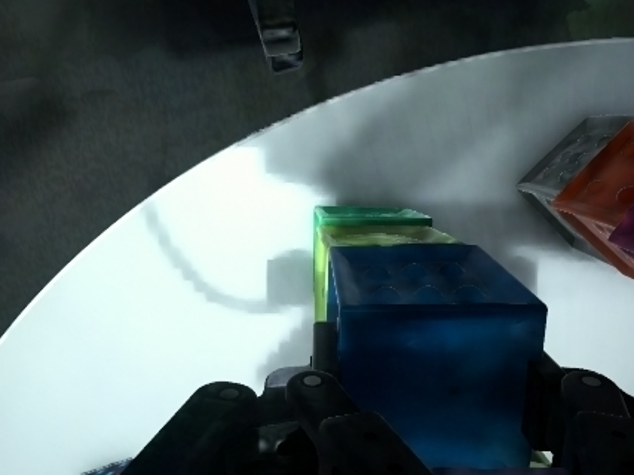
In this picture, how far from the camera is the spot at pixel (395,261)? Use a full sentence.
Judging by eye, the spot at pixel (395,261) is 177mm from the camera.

What is the direct line distance between the spot at pixel (386,134) and the spot at pixel (217,342)? Use a full sentence.
Going straight from the spot at pixel (386,134) to the spot at pixel (217,342) covers 159mm.

Give me the range from the camera to the spot at pixel (299,76). Use a full sentence.
The spot at pixel (299,76) appears at a camera distance of 987mm.

How much distance separates the camera from the spot at pixel (95,183)? Use a full sentence.
The camera sees the spot at pixel (95,183) at a depth of 1033mm.

Measure the spot at pixel (299,76) to the spot at pixel (95,183), straight line. Use a full sentence.
The vector from the spot at pixel (299,76) to the spot at pixel (95,183) has a length of 449mm.

What's the z-distance of the spot at pixel (217,342) from the camera? Use a full sentence.
The distance from the camera to the spot at pixel (217,342) is 321mm.

what is distance between the spot at pixel (170,288) and the spot at pixel (155,25)
Use a full sentence.
The estimated distance from the spot at pixel (155,25) to the spot at pixel (170,288) is 804mm.

